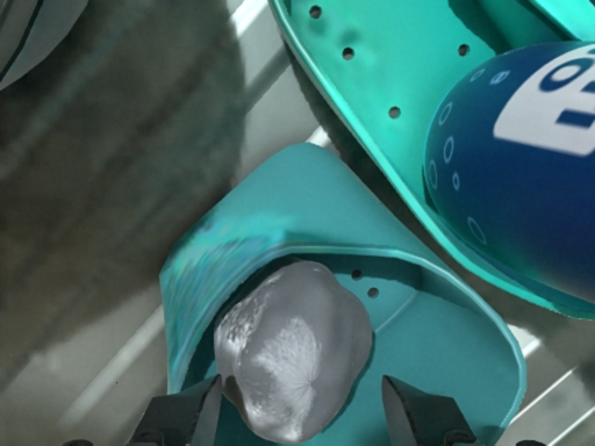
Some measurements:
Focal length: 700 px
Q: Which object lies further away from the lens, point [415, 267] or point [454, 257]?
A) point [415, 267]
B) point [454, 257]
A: A
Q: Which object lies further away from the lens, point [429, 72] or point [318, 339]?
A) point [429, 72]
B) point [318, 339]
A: A
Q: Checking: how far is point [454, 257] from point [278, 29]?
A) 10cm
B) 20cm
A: A
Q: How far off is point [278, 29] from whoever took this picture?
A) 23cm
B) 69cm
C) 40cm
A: A
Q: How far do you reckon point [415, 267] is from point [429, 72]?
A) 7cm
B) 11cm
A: A
